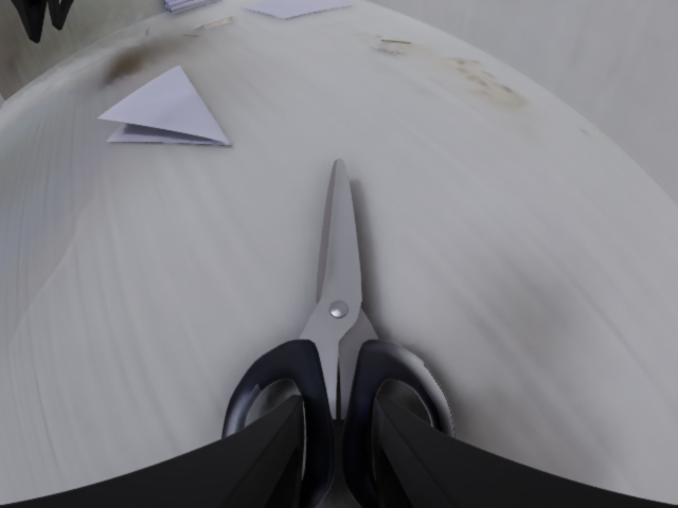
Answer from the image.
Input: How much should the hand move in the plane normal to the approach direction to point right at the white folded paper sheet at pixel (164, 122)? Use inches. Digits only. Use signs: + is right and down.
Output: [-4.0, -4.1]
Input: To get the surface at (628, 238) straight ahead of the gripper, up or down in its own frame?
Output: up
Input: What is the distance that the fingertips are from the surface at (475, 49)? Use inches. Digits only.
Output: 12.2
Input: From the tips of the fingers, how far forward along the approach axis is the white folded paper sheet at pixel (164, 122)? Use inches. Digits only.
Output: 3.8
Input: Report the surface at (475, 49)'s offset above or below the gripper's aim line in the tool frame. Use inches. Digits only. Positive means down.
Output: -8.0
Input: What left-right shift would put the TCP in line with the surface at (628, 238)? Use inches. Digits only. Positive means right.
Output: 6.4
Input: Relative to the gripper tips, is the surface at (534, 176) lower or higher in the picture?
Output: higher
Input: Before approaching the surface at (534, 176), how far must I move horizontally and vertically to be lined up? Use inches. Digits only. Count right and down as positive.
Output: [4.2, -2.9]
